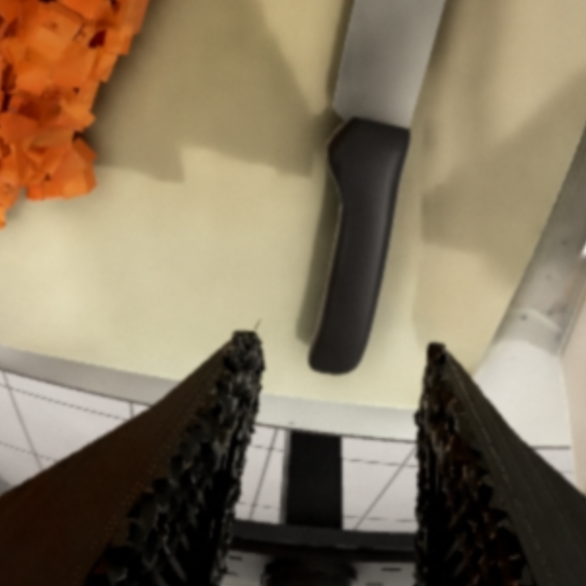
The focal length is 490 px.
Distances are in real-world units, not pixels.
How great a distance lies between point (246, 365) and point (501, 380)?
15.0 centimetres

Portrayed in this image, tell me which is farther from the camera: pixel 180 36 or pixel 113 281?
pixel 113 281

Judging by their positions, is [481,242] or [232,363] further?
[481,242]

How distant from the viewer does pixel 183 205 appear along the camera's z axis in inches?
5.41

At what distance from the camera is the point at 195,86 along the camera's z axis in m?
0.114

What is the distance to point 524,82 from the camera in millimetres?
107

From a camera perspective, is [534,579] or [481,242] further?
[481,242]

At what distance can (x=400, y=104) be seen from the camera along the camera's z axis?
4.28 inches

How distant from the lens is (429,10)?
94 millimetres

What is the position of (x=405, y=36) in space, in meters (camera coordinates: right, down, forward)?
(0.025, -0.059, 0.098)

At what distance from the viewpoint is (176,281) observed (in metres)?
0.156

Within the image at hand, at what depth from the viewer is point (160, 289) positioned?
0.520 feet

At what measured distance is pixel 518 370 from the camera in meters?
0.196

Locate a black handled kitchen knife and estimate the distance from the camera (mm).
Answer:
[357,265], 132 mm

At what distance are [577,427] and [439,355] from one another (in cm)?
10.4

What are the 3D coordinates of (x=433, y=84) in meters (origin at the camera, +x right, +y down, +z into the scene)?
(0.035, -0.052, 0.110)

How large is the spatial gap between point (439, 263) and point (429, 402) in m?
0.067
